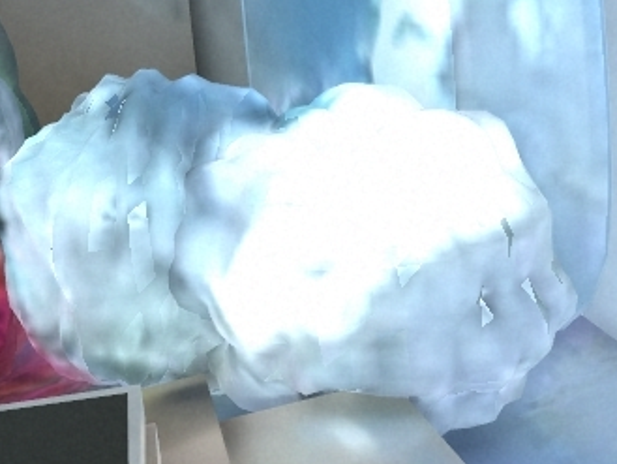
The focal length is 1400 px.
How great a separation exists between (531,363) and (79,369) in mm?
126

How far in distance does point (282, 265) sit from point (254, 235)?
1.0cm

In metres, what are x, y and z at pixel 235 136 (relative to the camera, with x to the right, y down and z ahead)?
(-0.020, -0.026, 0.382)

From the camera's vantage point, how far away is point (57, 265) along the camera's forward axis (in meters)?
0.369

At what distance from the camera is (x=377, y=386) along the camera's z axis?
0.339 meters

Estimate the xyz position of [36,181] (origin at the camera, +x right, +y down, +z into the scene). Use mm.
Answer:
(-75, -14, 378)

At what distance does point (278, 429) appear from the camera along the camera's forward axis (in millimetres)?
337

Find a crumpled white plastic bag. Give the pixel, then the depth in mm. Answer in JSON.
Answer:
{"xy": [111, 275], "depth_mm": 368}

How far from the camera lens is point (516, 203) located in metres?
0.348

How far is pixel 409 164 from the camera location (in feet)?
1.129

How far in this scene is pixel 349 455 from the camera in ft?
1.050

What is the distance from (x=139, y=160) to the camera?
0.373 m

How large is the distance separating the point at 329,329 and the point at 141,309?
0.064m

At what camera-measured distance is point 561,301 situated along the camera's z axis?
35.8 cm
